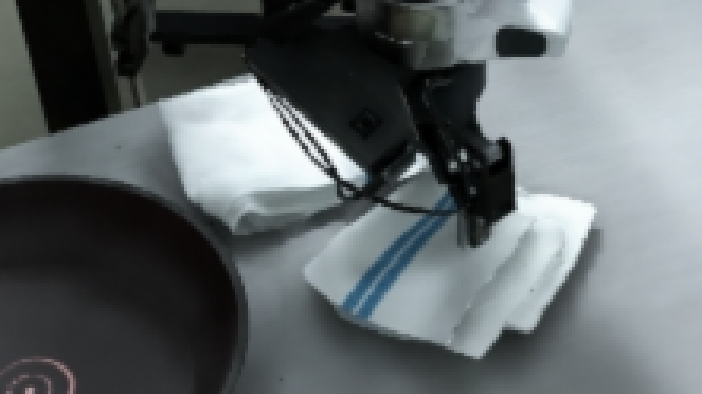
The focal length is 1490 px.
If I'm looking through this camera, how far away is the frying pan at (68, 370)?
100.4 cm
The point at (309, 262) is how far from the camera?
107.7 cm
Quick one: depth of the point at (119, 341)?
102.1 cm
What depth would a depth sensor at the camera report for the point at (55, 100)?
150.9 cm
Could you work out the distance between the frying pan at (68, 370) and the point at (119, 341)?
4.0 cm
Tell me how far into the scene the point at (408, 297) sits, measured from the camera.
100.2 cm
